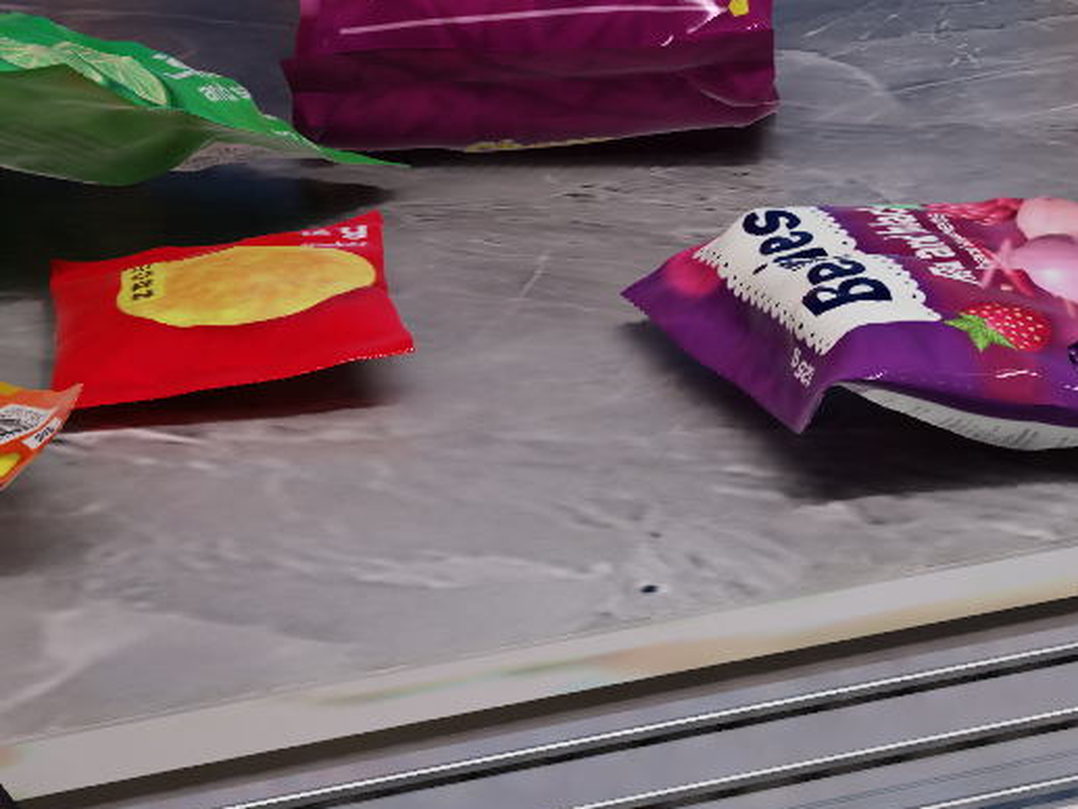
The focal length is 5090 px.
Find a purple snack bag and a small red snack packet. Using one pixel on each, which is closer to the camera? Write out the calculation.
Purple snack bag: pixel (449, 7), depth ≈ 133.0 cm
Small red snack packet: pixel (305, 295), depth ≈ 118.8 cm
Comparison: 118.8 < 133.0
Closer to the camera: small red snack packet
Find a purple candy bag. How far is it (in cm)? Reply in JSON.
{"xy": [1014, 355], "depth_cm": 112.7}
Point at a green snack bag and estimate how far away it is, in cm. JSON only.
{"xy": [128, 134], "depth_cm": 124.5}
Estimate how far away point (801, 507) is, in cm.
112.5
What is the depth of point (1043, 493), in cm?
113.5
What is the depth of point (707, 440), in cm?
116.2
